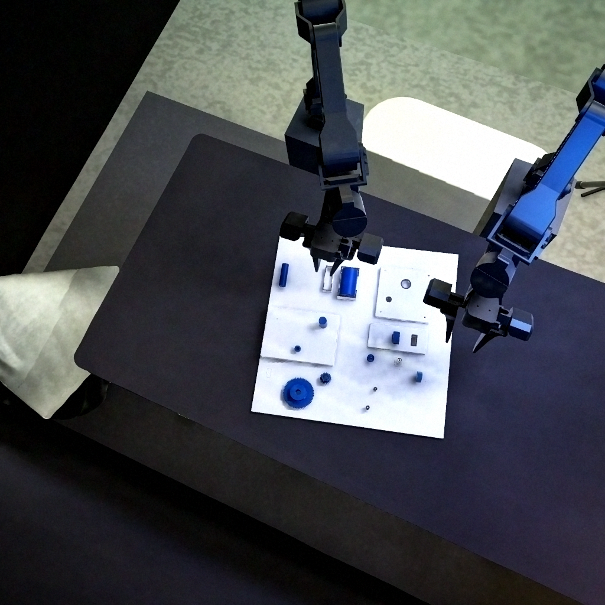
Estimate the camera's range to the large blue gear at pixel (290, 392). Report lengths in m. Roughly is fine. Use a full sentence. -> The estimated depth of the large blue gear at pixel (290, 392) from the camera is 1.2 meters.
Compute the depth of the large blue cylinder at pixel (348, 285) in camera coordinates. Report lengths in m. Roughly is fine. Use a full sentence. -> The distance from the camera to the large blue cylinder at pixel (348, 285) is 1.2 meters.
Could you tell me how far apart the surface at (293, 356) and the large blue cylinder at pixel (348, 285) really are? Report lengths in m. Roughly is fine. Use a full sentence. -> From the surface at (293, 356) to the large blue cylinder at pixel (348, 285) it is 0.2 meters.
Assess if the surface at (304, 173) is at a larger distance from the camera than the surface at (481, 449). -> Yes.
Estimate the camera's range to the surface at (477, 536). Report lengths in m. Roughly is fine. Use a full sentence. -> From the viewpoint of this photo, the surface at (477, 536) is 1.1 meters away.
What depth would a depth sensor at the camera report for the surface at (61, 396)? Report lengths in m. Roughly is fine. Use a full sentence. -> In camera coordinates, the surface at (61, 396) has a depth of 1.5 meters.
